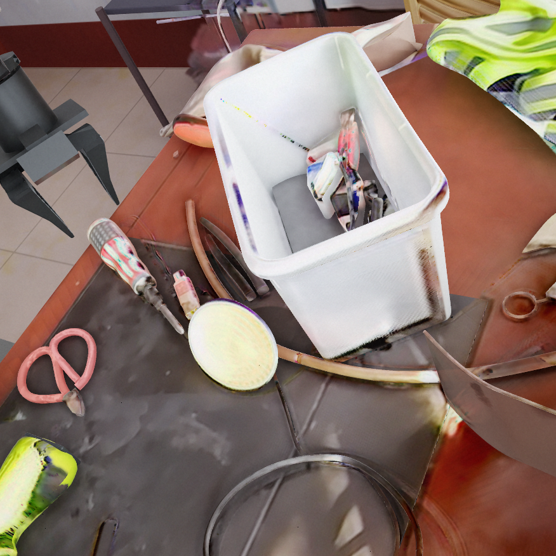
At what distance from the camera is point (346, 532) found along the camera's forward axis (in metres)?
0.457

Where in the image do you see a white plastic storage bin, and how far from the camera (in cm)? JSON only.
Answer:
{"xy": [273, 137], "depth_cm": 63.8}

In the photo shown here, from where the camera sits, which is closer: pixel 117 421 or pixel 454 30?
pixel 117 421

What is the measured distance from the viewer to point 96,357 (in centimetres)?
64.2

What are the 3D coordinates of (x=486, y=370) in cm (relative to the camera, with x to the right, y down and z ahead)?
(15.1, 6.7, 48.2)

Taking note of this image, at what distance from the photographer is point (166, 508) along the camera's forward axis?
517 mm

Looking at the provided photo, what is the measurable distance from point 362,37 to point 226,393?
1.324 feet

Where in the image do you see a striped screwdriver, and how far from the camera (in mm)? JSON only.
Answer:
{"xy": [136, 272], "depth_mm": 666}

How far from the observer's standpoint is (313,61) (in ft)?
1.961

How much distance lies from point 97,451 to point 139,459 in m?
0.044

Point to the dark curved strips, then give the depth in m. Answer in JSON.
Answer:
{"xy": [238, 256], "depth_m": 0.650}

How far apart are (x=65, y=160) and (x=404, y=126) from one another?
269mm

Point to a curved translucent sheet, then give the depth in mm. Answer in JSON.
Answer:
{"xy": [516, 423], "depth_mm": 401}

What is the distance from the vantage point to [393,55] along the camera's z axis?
0.756 meters

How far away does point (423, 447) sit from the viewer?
0.476 metres

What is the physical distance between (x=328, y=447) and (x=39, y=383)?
30.5cm

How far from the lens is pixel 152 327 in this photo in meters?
0.643

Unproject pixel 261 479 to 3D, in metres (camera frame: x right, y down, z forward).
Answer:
(-0.012, 0.151, 0.504)

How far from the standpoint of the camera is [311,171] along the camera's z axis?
614mm

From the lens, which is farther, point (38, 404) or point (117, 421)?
point (38, 404)

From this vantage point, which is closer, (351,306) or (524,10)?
(351,306)
